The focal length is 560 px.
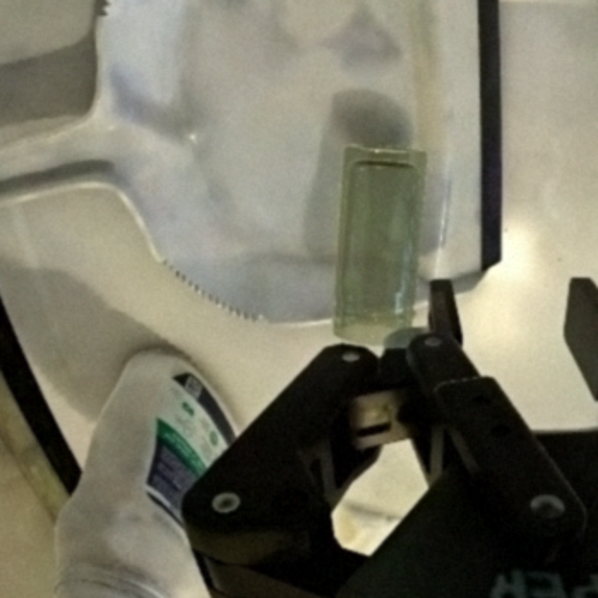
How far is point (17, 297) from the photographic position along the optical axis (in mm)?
389

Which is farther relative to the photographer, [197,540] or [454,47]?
[454,47]

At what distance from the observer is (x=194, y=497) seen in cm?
8.5

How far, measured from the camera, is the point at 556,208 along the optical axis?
0.313 metres

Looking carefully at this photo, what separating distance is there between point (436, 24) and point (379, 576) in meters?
0.265

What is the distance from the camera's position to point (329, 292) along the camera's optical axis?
1.097 feet

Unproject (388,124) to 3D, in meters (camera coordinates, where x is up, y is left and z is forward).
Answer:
(0.096, -0.047, 0.298)

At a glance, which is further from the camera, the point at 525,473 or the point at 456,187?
the point at 456,187

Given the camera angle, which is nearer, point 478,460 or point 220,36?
point 478,460

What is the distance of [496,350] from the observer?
0.371 metres

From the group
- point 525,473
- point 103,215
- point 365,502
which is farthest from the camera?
point 365,502

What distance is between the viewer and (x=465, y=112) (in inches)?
11.14

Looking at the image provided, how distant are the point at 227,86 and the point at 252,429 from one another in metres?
0.243

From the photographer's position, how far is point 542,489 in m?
0.071

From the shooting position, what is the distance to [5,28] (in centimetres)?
28.9

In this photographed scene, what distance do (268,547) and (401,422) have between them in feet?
0.170

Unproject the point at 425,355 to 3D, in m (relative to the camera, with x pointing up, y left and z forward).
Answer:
(-0.012, -0.027, 0.117)

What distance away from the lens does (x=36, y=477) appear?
55.9cm

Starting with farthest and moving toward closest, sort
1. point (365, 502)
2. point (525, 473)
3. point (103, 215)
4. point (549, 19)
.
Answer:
point (365, 502) > point (103, 215) > point (549, 19) > point (525, 473)

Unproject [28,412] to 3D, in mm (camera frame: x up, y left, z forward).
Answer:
(-119, 298, 561)

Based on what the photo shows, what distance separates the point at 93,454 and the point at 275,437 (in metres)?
0.270

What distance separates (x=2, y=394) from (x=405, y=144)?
463 millimetres

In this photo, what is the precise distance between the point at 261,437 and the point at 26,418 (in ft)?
1.814
